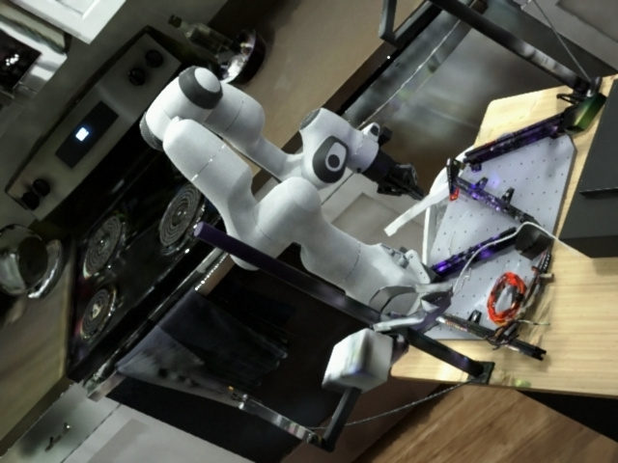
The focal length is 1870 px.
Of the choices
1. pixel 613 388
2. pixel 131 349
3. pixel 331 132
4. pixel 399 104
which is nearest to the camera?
pixel 613 388

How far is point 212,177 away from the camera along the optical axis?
156.33 inches

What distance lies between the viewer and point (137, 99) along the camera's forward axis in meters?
5.255

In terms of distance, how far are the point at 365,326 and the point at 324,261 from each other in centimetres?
111.9

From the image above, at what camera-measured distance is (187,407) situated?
17.463 ft

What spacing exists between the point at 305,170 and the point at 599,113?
2.379 feet

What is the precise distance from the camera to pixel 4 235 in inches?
220.40

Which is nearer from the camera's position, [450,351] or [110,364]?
[450,351]

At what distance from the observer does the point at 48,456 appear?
5.515 meters

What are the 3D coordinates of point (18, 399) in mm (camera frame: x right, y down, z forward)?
(-847, 492, 5461)

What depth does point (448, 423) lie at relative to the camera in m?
5.247

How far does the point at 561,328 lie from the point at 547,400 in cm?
69.7

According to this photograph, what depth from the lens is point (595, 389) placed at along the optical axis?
3.485m

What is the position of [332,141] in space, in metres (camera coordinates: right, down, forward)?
(0.054, -0.206, 4.261)

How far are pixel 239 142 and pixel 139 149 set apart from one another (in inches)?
50.35

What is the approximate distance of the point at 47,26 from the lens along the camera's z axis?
4.846 meters

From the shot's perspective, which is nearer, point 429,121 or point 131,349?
point 429,121
